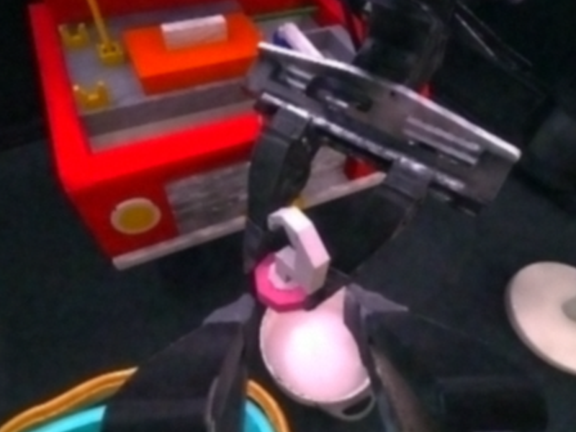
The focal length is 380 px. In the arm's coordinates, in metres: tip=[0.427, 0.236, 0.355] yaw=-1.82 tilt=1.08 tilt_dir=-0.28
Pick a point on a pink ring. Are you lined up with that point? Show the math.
Pink ring: pixel (297, 300)
Where the gripper would land if lowered straight down: (280, 415)
Offset right in the picture ≈ 0.003 m
Offset up in the picture ≈ 0.025 m
Picture right, in the arm's axes = (cos(yaw), sin(yaw)) = (cos(-1.82), sin(-1.82)) = (-0.247, -0.969)
Picture up, in the arm's axes = (-sin(yaw), cos(yaw)) = (0.969, -0.247)
Move = offset right * picture right + offset up * picture up = 0.003 * (-0.247, -0.969) + 0.025 * (0.969, -0.247) = (0.023, -0.009) m
New position = tip + move = (0.427, 0.236) + (0.023, -0.009) = (0.450, 0.227) m
Distance to move = sqrt(0.023^2 + (-0.009)^2) = 0.025 m
Lined up (within 0.02 m)? 0.025 >= 0.02, so no
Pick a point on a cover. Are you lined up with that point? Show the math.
Cover: pixel (190, 64)
Where the gripper would land if lowered straight down: (280, 415)
Offset right in the picture ≈ -0.077 m
Offset up in the picture ≈ 0.248 m
Picture right, in the arm's axes = (cos(yaw), sin(yaw)) = (cos(-1.82), sin(-1.82)) = (-0.247, -0.969)
Picture up, in the arm's axes = (-sin(yaw), cos(yaw)) = (0.969, -0.247)
Move = offset right * picture right + offset up * picture up = -0.077 * (-0.247, -0.969) + 0.248 * (0.969, -0.247) = (0.259, 0.013) m
New position = tip + move = (0.427, 0.236) + (0.259, 0.013) = (0.686, 0.249) m
Distance to move = sqrt(0.259^2 + 0.013^2) = 0.259 m
Lined up (within 0.02 m)? 0.259 >= 0.02, so no
